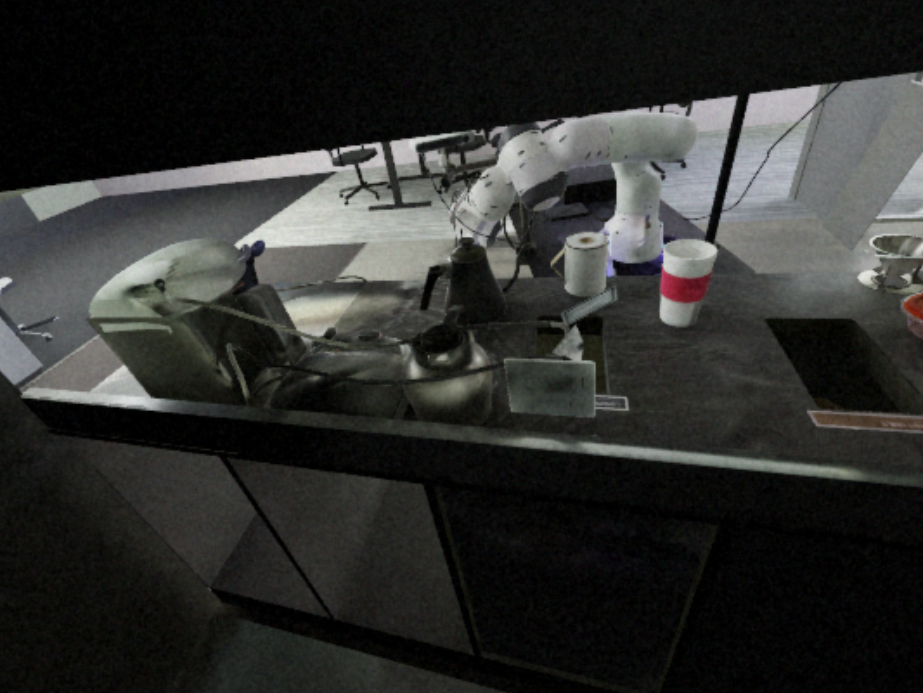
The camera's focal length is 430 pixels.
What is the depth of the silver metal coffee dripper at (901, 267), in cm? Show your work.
Physical size ≈ 12.6 cm
Edges: (893, 294), (912, 235)
Size in the image = √((912 − 893)² + (294 − 235)²) = 62 px
Distance from the camera = focal length × physical size ÷ size in the image = 430 × 12.6 ÷ 62 = 87.4 cm
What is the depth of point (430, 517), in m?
1.424
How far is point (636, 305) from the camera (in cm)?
95.6
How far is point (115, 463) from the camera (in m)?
1.067
